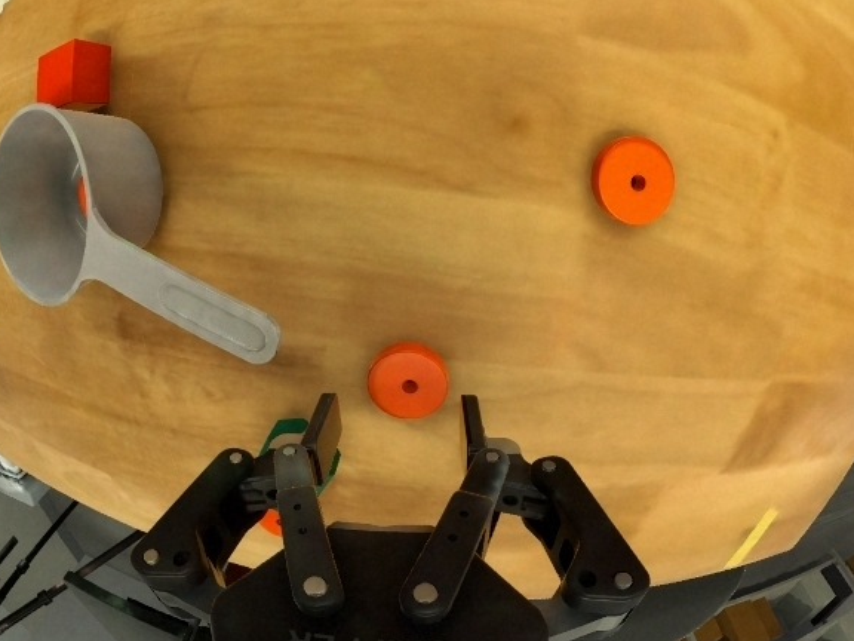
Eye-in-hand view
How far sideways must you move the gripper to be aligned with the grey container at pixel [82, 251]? left 17.2 centimetres
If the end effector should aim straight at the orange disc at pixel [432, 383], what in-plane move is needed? right 1.4 centimetres, then up 0.7 centimetres
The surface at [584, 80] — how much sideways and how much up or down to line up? right 7.8 centimetres, then up 14.2 centimetres
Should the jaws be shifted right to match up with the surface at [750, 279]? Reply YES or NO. YES
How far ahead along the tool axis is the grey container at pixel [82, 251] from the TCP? approximately 1.1 centimetres
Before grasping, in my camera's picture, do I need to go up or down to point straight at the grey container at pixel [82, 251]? up
